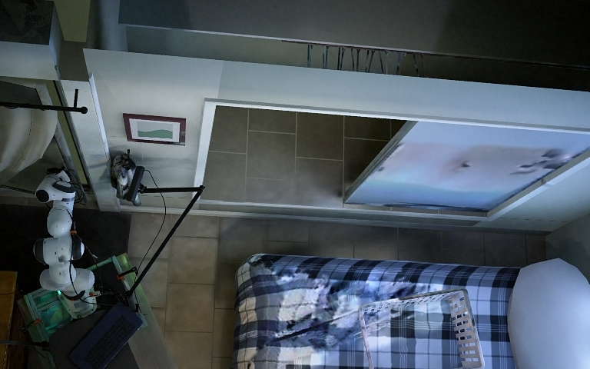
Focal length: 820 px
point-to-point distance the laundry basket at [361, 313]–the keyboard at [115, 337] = 4.2 feet
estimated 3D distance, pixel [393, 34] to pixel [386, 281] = 4.8 feet
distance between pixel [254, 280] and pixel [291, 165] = 2.8 feet
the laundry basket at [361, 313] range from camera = 14.2 feet
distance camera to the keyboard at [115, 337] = 13.4 feet
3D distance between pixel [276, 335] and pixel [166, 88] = 5.7 feet
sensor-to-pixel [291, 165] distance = 16.7 feet
